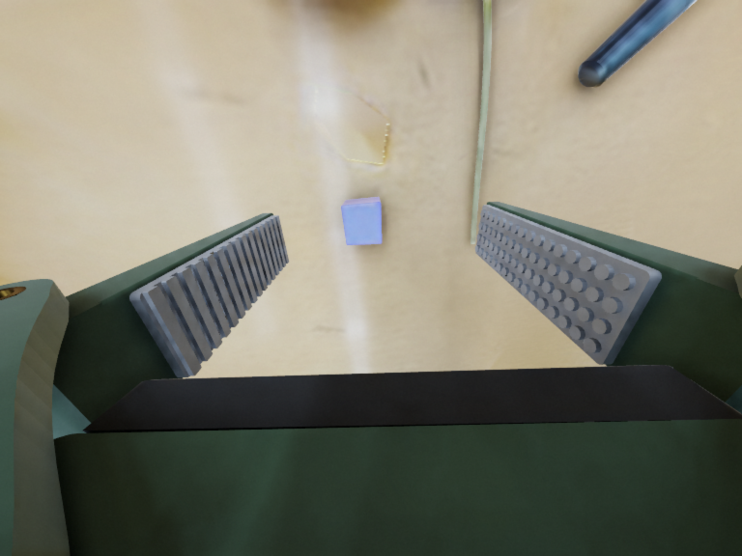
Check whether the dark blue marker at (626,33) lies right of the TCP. yes
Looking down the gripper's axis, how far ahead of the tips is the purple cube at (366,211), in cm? Around 5.0 centimeters to go.
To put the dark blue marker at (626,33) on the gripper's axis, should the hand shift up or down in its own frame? You'd move up.
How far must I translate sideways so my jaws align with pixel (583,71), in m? From here, 0.129 meters right.
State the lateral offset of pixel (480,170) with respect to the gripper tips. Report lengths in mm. Just about 76 millimeters right.
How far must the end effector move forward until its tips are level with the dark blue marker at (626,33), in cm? About 6.5 centimeters.
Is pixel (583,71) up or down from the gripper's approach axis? Move the gripper up.
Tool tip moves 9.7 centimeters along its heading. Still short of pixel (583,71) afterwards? no
